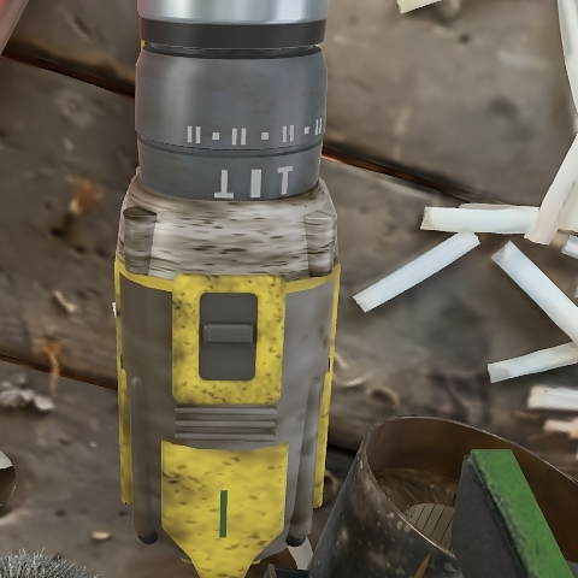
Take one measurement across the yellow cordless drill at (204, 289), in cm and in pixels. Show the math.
Actual span ≈ 5.2 cm
Edge pixels: (115, 289), (338, 289)
Apparent span = 338 − 115 = 223 px
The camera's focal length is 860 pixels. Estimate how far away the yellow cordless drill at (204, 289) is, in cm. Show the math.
Distance = focal length × actual span / apparent span = 860 × 5.2 / 223 = 20.1 cm
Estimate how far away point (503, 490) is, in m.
0.145
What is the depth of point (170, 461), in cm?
20.5
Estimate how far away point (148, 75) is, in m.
0.183
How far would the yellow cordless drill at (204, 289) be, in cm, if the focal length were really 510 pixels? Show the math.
Distance = focal length × actual span / apparent span = 510 × 5.2 / 223 = 11.9 cm
